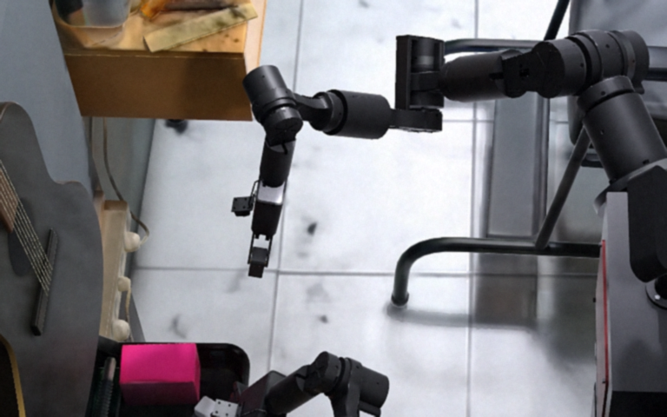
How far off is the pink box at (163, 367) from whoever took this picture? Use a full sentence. From the viewpoint of this photo, the pink box at (163, 367) is 305 cm away.
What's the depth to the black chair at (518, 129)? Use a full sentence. Seen from the camera, the black chair at (518, 129) lies at a depth of 385 cm.
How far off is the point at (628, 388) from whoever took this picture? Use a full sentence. The camera sees the point at (628, 388) at a depth of 243 cm.
